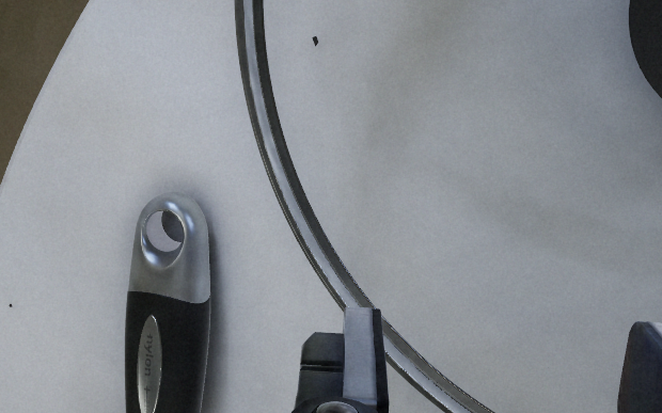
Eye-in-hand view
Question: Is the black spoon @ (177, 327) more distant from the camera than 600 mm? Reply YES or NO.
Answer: NO

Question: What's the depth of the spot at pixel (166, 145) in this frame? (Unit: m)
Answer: It's about 0.307 m away.

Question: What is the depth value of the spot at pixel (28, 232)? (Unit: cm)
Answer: 33.8 cm or so.

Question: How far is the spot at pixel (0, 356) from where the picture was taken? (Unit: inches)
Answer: Roughly 14.2 in.

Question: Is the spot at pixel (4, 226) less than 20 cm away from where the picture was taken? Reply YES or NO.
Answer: NO

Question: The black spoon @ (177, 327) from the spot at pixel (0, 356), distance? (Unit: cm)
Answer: ~10.5 cm

